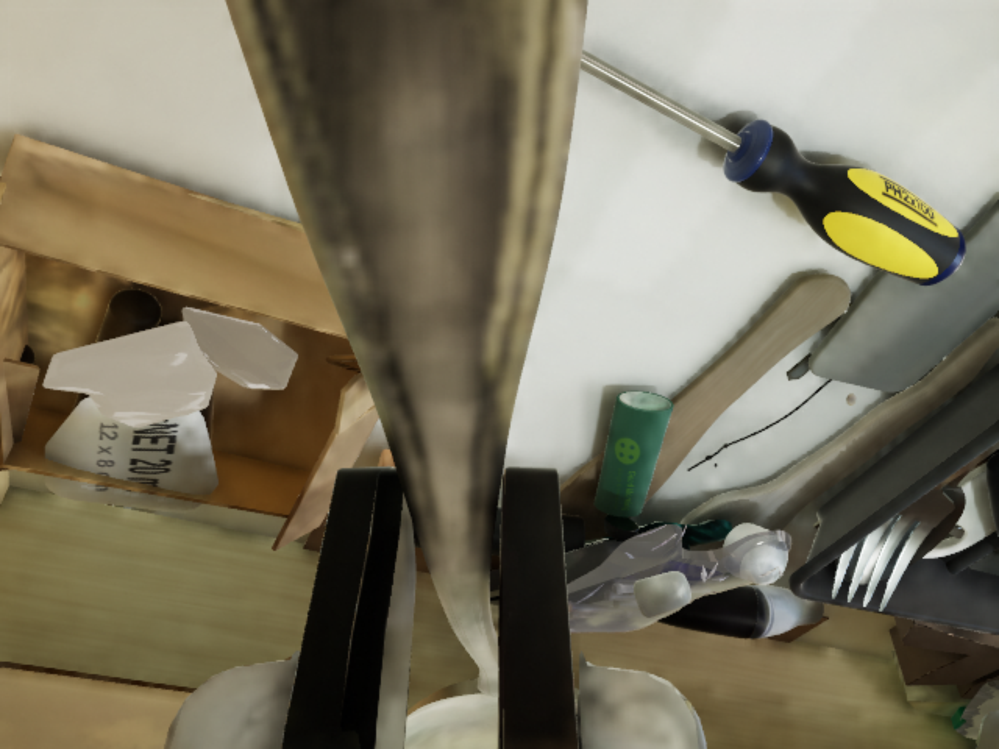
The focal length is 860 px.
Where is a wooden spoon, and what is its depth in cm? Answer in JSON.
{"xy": [839, 456], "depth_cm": 43.2}
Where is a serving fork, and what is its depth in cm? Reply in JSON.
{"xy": [938, 503], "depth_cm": 44.4}
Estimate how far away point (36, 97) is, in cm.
28.8
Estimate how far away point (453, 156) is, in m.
0.065
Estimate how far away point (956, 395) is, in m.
0.408
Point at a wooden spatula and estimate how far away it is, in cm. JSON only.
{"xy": [734, 375], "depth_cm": 38.7}
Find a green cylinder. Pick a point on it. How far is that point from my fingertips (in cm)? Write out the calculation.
Where the fingertips would meet: pixel (458, 520), depth: about 11.1 cm
Green cylinder: pixel (640, 414), depth: about 39.0 cm
Ahead = object depth - fingertip depth = 39.0 - 11.1 = 27.9 cm
Right of the fingertips: about 7.0 cm
Down from the fingertips: about -0.1 cm
Total distance = sqrt(ahead^2 + right^2 + down^2) = sqrt(27.9^2 + 7.0^2 + (-0.1)^2) = 28.8 cm
